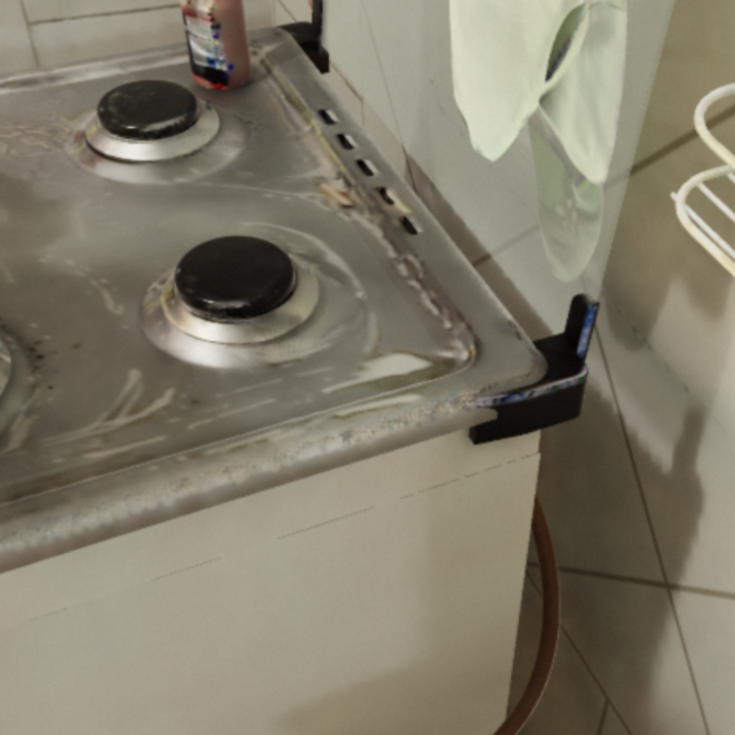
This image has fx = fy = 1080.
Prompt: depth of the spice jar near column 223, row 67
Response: 0.942 m

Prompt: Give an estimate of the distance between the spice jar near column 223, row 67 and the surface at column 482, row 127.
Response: 0.309 m

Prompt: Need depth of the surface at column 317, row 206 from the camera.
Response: 0.827 m

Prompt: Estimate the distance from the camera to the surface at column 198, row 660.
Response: 0.729 m

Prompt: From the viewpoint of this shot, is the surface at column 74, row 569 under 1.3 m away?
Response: yep

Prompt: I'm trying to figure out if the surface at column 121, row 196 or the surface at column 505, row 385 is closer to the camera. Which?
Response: the surface at column 505, row 385

